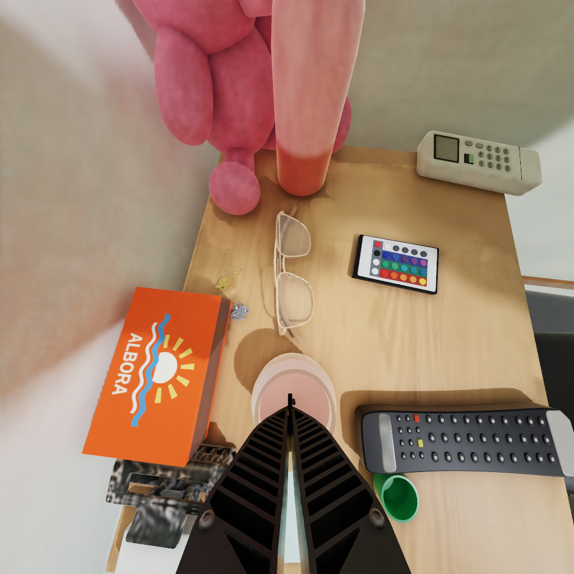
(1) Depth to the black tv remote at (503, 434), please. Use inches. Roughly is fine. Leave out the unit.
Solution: 6
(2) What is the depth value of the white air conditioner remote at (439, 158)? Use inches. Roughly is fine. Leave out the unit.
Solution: 8
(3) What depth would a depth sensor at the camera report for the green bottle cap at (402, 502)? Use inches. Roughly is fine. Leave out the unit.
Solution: 6
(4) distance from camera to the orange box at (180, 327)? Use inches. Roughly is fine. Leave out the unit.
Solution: 6
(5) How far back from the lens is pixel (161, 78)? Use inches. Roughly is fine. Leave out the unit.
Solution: 5
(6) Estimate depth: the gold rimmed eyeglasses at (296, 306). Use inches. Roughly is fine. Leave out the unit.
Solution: 7
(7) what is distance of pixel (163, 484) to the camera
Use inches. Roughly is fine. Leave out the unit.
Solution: 6
